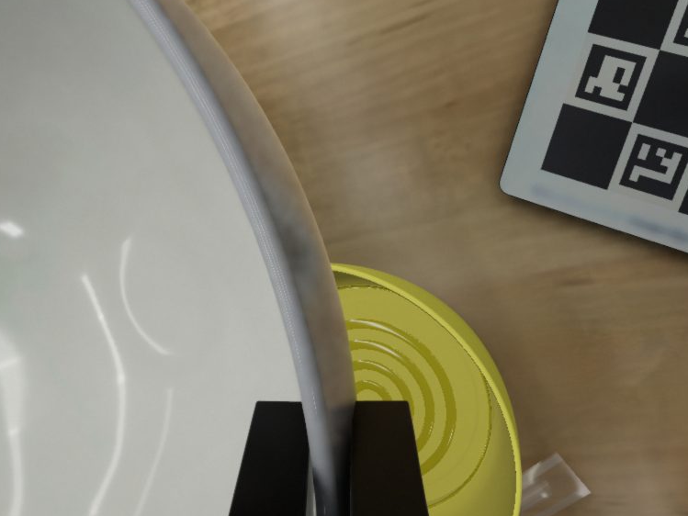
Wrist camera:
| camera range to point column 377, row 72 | 0.235 metres. |
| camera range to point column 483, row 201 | 0.229 metres. |
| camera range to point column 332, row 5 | 0.236 metres. |
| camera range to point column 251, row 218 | 0.072 metres. |
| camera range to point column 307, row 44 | 0.243 metres. |
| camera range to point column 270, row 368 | 0.151 metres. |
